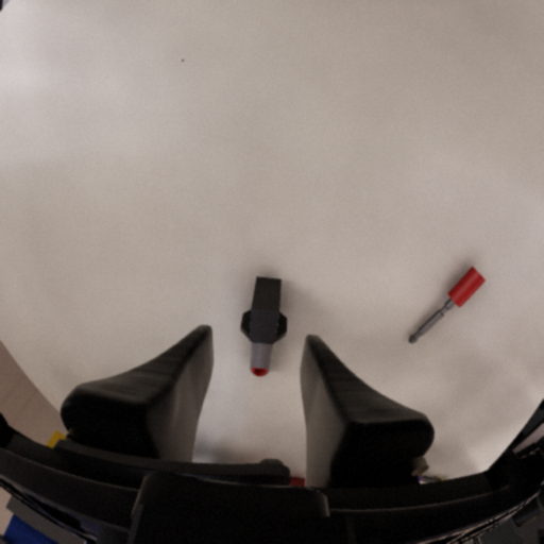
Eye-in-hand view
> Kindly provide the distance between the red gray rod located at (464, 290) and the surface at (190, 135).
Roughly 7.1 in
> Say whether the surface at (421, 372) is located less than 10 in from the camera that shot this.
Yes
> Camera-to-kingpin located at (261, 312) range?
Roughly 5.1 in
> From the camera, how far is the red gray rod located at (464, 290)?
Roughly 5.4 in
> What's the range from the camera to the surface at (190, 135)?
Roughly 4.7 in
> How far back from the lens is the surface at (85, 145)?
Roughly 4.7 in
